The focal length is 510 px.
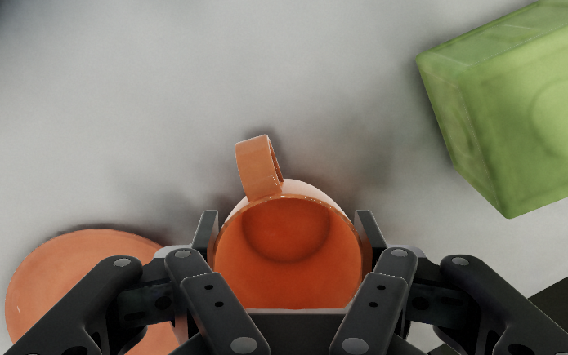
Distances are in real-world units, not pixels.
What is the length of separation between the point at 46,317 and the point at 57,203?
108mm

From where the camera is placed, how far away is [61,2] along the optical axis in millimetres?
201

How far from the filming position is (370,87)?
0.704 ft

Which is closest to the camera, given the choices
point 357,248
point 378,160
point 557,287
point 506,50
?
point 506,50

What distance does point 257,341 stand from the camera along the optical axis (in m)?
0.118

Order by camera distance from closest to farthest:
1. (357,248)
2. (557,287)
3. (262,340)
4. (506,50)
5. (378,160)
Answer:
(262,340) → (506,50) → (357,248) → (378,160) → (557,287)

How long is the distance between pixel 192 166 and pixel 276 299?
6.8 cm

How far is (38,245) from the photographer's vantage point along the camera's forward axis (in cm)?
23.6

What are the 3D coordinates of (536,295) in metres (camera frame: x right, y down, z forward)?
(0.379, 0.177, 0.782)

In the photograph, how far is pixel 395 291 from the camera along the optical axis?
139 mm

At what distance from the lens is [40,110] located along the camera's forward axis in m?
0.215

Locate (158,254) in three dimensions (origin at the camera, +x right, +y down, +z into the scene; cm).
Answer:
(-4.4, 2.7, 17.7)

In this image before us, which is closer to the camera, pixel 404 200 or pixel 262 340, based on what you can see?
pixel 262 340

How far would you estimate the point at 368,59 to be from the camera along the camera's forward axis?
21.1 centimetres

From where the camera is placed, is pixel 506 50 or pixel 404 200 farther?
pixel 404 200

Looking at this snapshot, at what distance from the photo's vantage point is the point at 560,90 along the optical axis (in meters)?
0.162

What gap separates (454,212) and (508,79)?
87mm

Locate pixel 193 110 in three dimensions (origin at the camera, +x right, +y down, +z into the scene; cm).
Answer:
(-3.8, -2.8, 21.7)

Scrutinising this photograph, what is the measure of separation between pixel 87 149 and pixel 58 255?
0.053 metres

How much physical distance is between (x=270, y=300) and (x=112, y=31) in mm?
128

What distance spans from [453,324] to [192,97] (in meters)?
0.132

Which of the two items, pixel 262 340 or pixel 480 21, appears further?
pixel 480 21

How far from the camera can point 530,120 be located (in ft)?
0.542
